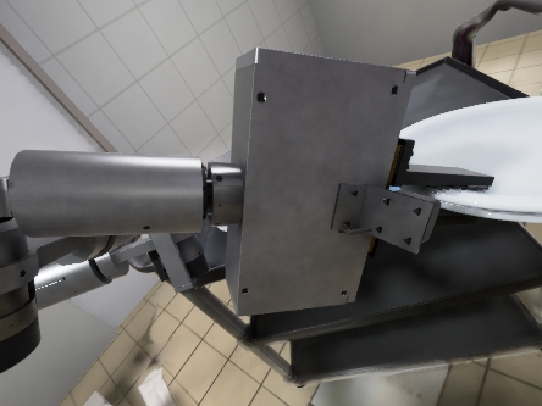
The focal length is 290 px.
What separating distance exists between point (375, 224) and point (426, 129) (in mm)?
196

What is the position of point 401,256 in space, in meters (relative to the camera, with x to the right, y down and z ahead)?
(0.388, 0.169, 0.878)

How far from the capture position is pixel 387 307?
0.78 meters

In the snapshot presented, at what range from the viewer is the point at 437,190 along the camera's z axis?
0.652 feet

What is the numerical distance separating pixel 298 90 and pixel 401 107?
0.188 ft

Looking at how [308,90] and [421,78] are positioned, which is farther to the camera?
[421,78]

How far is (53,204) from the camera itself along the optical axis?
119 millimetres

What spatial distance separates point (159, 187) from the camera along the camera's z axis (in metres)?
0.13

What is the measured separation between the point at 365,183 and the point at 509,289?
0.78m

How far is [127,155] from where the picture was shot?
0.14 m

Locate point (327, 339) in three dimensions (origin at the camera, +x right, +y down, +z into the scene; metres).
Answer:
(0.230, 0.575, 1.162)

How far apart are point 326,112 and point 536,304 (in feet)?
4.63

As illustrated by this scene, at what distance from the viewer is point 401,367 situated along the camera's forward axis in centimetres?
98.5

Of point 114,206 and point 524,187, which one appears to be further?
point 524,187

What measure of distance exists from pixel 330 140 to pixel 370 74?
34 millimetres

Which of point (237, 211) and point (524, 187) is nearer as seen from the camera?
point (237, 211)

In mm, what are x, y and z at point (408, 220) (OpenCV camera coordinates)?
(68, 10, 149)

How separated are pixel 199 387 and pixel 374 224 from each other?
1.61 meters

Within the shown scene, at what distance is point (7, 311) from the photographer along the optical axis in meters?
0.13

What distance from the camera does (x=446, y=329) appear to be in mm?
1017

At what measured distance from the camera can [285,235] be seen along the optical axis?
0.16 m

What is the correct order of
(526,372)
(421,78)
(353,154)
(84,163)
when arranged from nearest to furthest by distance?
1. (84,163)
2. (353,154)
3. (421,78)
4. (526,372)

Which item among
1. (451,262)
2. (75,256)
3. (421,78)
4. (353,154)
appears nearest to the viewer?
(353,154)
